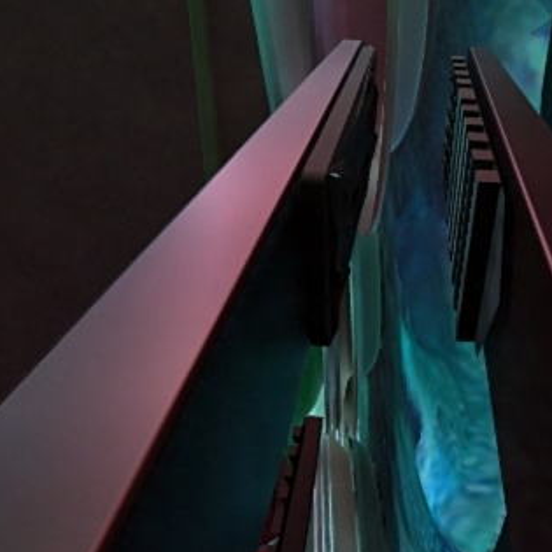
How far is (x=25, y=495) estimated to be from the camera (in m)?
0.022

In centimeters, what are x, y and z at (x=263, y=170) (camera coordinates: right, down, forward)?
(-0.1, -0.9, 3.7)

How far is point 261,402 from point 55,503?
1.6cm

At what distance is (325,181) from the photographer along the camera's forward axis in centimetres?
3.7

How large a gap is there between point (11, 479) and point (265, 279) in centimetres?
1.4

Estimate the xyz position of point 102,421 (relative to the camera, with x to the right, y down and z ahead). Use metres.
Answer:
(-0.006, 0.005, 0.024)

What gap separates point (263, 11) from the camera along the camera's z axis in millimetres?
71

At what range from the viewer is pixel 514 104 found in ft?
0.139

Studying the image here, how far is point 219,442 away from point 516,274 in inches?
0.89

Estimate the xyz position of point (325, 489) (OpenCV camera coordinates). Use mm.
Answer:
(48, 135, 386)

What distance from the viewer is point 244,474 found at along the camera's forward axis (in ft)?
0.114

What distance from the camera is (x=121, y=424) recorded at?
0.077 feet

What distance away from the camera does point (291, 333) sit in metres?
0.042

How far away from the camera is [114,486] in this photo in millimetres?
22

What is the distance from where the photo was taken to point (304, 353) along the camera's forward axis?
0.158 feet
